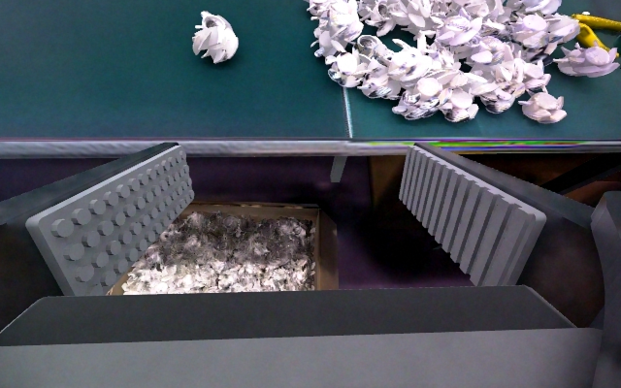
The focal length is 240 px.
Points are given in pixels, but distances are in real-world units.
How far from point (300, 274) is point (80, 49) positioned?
0.574 m

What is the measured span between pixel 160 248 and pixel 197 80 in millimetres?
512

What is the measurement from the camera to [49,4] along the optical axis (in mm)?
347

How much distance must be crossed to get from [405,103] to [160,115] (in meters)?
0.272

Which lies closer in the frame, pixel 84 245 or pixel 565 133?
pixel 84 245

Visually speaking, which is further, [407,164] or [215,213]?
[215,213]

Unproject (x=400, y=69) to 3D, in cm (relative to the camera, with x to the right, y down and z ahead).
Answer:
(9.4, -13.1, 25.4)

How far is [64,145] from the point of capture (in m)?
0.257

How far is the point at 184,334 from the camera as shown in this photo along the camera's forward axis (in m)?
0.021

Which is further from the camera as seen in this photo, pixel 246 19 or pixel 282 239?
pixel 282 239

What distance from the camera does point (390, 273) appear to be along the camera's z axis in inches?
36.33

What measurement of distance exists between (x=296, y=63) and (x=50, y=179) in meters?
1.316

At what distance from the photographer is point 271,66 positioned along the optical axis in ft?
1.015

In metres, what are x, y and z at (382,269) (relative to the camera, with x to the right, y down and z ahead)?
(0.279, 0.290, 0.928)

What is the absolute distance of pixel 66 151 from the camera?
0.267 m

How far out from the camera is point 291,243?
25.77 inches

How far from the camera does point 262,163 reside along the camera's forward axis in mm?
1112

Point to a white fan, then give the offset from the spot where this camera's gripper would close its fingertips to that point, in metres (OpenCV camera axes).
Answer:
(407, 69), offset (0.107, -0.118, 0.149)
